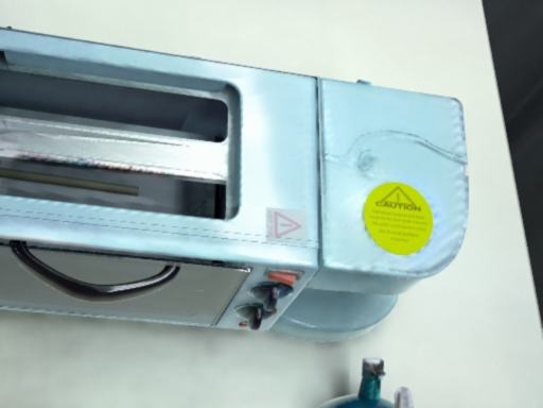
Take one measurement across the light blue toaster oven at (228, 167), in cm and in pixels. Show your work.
Real size ≈ 23.9 cm
Endpoints: (212, 326), (240, 64)
Size in the image = √((240 − 212)² + (326 − 64)²) = 263 px
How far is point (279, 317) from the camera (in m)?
0.92
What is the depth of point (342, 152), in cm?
80.8
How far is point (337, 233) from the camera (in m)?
0.78
